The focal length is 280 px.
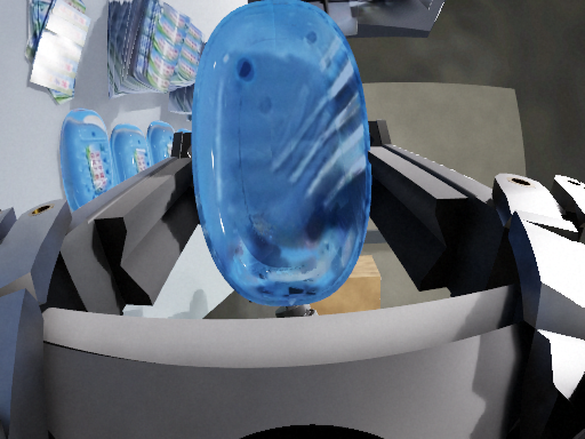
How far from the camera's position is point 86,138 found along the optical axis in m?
0.20

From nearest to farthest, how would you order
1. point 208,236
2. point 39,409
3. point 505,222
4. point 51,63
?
point 39,409 → point 505,222 → point 208,236 → point 51,63

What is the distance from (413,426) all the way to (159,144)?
369 mm

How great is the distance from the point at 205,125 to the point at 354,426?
0.330ft

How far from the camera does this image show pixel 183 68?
0.30 metres

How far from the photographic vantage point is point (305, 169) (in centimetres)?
10.9

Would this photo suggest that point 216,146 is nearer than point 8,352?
No

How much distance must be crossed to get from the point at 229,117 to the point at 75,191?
0.622ft

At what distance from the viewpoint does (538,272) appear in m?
0.02

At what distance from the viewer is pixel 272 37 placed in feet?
0.33

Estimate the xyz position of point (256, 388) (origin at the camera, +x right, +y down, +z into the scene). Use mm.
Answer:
(-2, 11, 16)

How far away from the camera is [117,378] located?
0.02 m

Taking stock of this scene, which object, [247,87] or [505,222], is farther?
[247,87]

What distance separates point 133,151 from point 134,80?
80mm

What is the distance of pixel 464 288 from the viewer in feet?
0.16

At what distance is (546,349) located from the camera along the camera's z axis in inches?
0.43

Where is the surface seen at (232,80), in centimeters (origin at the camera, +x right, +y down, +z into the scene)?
(-2.4, -5.6, 10.4)
